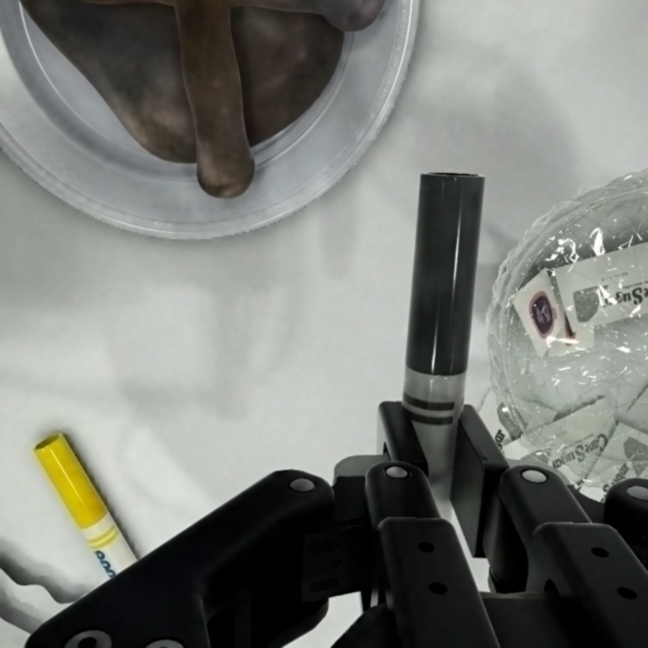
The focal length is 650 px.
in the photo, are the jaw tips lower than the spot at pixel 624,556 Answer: No
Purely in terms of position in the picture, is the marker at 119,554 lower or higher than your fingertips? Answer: Lower
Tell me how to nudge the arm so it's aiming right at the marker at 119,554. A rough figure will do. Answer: 13 centimeters left / 12 centimeters down
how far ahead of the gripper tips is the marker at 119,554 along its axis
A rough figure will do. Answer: About 12 centimeters
